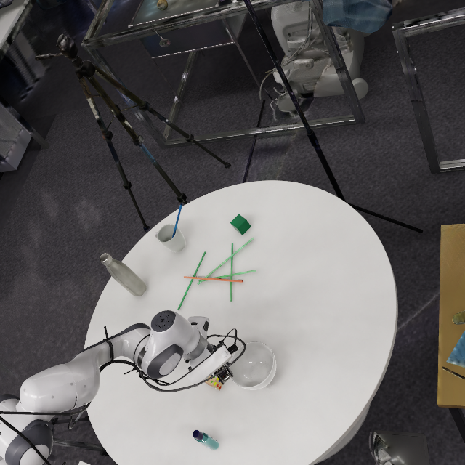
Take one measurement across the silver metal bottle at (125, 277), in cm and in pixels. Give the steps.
True size ≈ 6.9 cm
Edges: (119, 284), (132, 271)
Size in the image = √((132 - 119)² + (284 - 271)²) = 18 px
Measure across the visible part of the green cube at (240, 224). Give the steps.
True size ≈ 6.7 cm
Edges: (234, 218), (247, 231)
Size in the image = √((247 - 234)² + (231 - 218)²) = 18 px
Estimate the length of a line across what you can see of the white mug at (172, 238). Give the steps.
True size ≈ 12.1 cm
Edges: (161, 227), (183, 249)
Size in the image = √((183 - 161)² + (249 - 227)²) = 31 px
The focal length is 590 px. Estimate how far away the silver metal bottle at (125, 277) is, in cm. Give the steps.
Distance from the camera = focal length × true size / size in the image = 590 × 6.9 / 18 = 226.2 cm
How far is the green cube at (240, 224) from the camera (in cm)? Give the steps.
Distance from the camera = focal length × true size / size in the image = 590 × 6.7 / 18 = 219.6 cm
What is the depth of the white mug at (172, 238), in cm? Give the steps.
Distance from the camera = focal length × true size / size in the image = 590 × 12.1 / 31 = 230.3 cm
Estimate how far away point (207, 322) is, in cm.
170.5
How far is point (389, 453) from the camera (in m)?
2.320
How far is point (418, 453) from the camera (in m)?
2.277
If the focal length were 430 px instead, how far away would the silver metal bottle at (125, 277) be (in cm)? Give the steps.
Distance from the camera = focal length × true size / size in the image = 430 × 6.9 / 18 = 164.8 cm
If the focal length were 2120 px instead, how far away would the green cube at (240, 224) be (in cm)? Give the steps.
Distance from the camera = focal length × true size / size in the image = 2120 × 6.7 / 18 = 789.1 cm
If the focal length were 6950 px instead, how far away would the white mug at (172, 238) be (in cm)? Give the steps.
Distance from the camera = focal length × true size / size in the image = 6950 × 12.1 / 31 = 2712.7 cm
